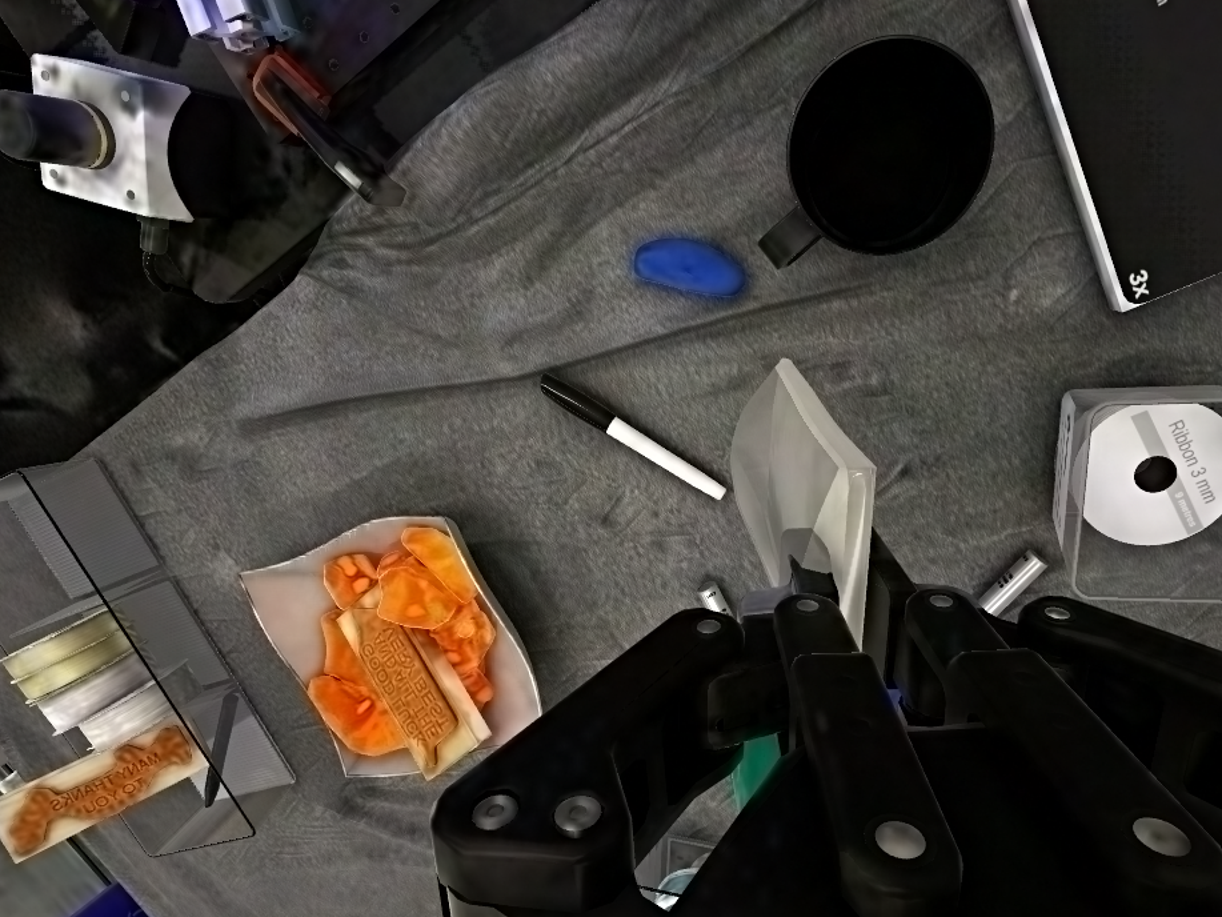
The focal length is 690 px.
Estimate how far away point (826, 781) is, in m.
0.077
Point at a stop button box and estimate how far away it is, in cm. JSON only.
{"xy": [92, 147], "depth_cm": 38.7}
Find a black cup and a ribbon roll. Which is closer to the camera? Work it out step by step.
Black cup: at (910, 135), depth ≈ 34.4 cm
Ribbon roll: at (68, 637), depth ≈ 52.4 cm
Depths: 34.4 < 52.4
Closer to the camera: black cup
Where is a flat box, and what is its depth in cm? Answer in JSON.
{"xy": [1185, 87], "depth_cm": 32.5}
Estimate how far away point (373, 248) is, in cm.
44.5
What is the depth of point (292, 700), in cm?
58.6
